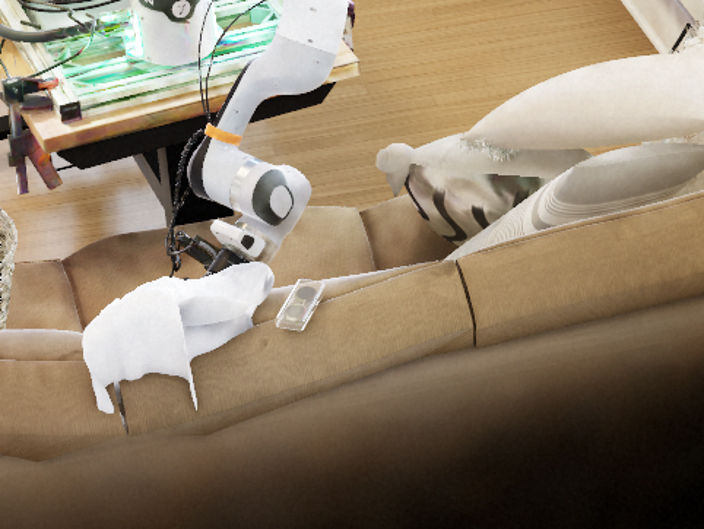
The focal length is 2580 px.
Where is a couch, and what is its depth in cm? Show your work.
Location: (690, 243)
Opposite edges: (661, 201), (680, 301)
Apparent size = √((680 − 661)² + (301 − 201)²) = 102 px
True size ≈ 15.9 cm
Depth = focal length × true size ÷ apparent size = 2580 × 15.9 ÷ 102 = 402.2 cm
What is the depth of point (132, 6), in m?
4.696
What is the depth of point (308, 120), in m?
5.977
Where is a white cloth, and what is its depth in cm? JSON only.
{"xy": [136, 341], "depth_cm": 379.6}
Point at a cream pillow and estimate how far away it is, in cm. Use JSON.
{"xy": [678, 91], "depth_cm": 416.3}
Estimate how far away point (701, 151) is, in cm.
418.7
